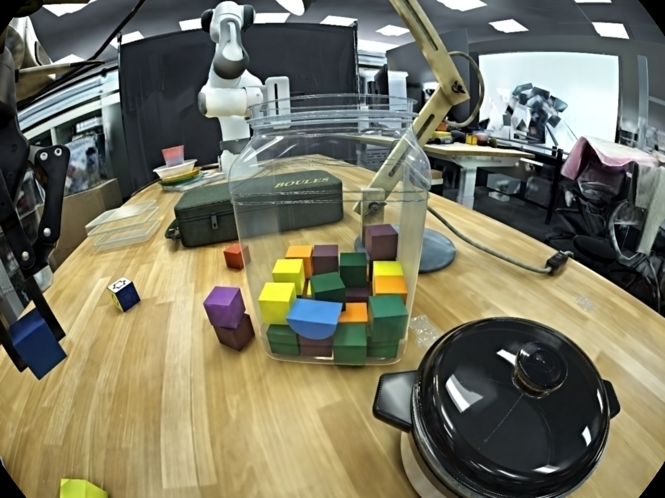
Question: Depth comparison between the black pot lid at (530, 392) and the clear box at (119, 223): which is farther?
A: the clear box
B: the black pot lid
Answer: A

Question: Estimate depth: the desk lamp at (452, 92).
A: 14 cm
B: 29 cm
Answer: B

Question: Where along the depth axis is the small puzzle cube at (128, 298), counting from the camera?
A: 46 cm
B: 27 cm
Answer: B

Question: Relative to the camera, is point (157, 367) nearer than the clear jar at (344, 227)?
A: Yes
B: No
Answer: B

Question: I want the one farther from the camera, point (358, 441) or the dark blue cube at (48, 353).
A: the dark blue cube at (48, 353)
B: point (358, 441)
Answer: B

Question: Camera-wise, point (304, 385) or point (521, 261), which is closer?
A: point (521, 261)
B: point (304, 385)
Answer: B

